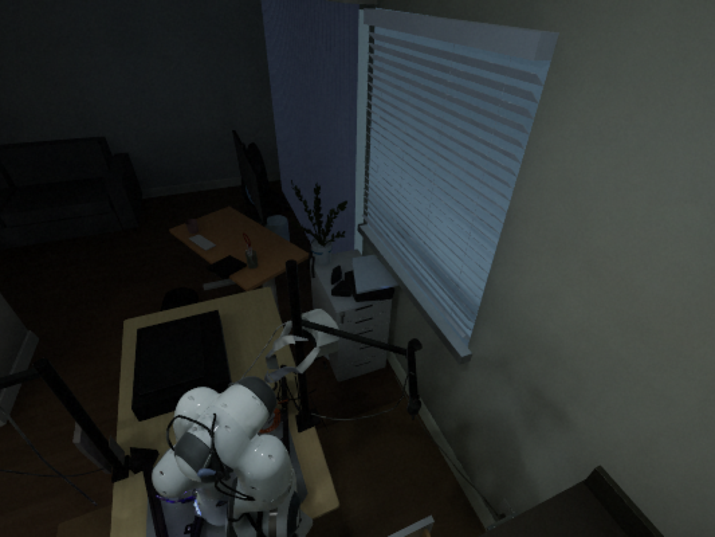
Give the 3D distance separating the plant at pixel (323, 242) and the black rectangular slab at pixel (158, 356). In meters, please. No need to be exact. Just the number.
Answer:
1.2
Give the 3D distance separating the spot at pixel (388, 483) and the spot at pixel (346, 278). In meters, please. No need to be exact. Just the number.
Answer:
1.2
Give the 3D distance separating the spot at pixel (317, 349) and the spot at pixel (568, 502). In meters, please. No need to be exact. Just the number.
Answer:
0.9
